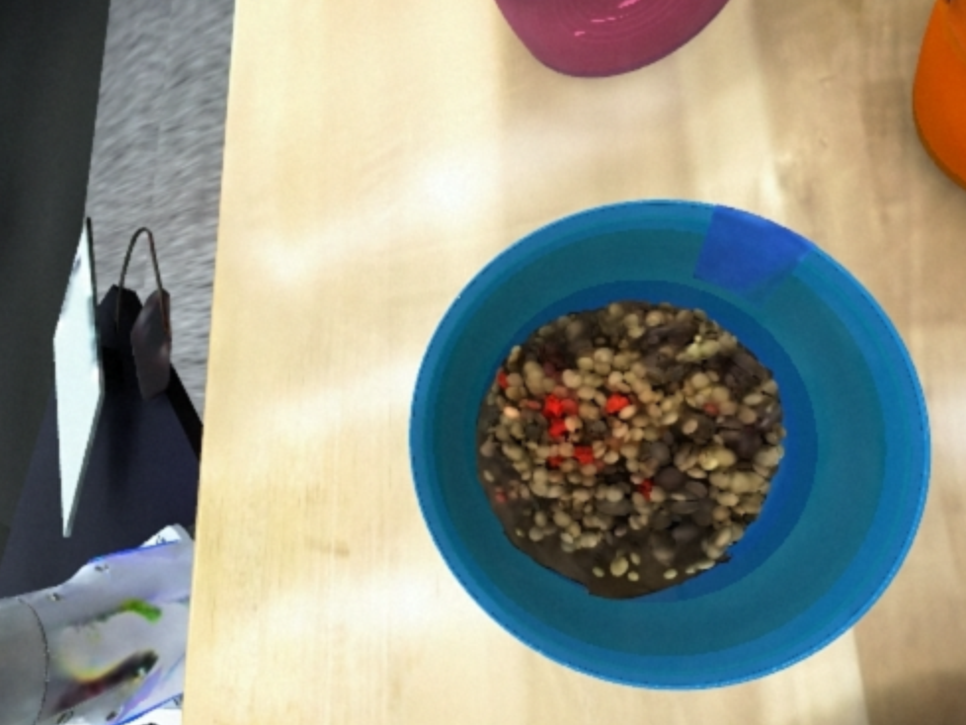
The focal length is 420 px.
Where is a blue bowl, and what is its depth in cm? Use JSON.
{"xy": [840, 504], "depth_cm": 10.3}
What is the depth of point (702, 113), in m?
0.163
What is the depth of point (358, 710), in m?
0.178
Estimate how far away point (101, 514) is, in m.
0.571
